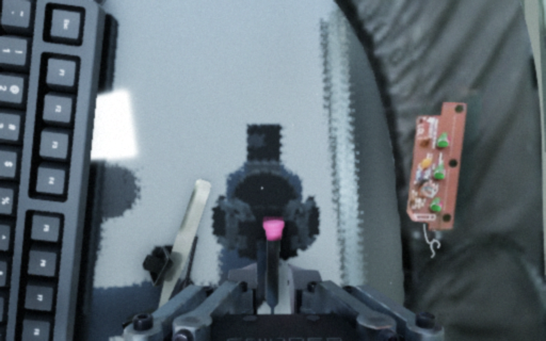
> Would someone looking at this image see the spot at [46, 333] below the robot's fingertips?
Yes.
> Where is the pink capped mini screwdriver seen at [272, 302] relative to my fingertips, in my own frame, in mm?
It needs 1 mm right, 21 mm down and 6 mm forward.
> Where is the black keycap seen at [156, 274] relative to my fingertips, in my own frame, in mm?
It needs 64 mm left, 6 mm down and 9 mm forward.
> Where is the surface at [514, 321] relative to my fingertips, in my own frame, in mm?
It needs 140 mm right, 35 mm down and 8 mm forward.
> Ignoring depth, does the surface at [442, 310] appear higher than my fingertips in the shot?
No.
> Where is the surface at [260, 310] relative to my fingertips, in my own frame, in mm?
It needs 6 mm left, 29 mm down and 13 mm forward.
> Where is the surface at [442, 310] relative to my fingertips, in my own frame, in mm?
It needs 98 mm right, 28 mm down and 8 mm forward.
